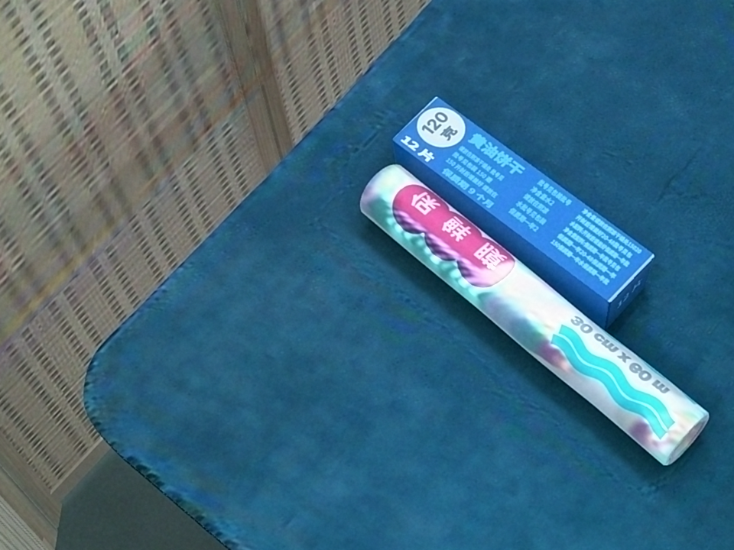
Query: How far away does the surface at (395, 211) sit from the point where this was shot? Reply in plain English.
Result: The depth is 103.2 cm.
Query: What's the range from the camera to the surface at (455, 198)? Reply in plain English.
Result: About 104.5 cm from the camera.
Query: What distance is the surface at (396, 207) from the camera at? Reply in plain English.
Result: The camera is 103.2 cm from the surface at (396, 207).
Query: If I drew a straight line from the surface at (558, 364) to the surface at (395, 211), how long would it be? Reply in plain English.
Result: roughly 16.8 cm
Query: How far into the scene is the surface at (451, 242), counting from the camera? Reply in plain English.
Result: Estimated at 101.1 cm.
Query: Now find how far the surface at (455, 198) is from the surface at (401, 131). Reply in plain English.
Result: They're about 6.6 cm apart.
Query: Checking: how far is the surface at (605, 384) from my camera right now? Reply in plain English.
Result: 95.1 cm.
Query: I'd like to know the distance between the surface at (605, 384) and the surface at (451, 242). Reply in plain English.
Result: ~15.3 cm
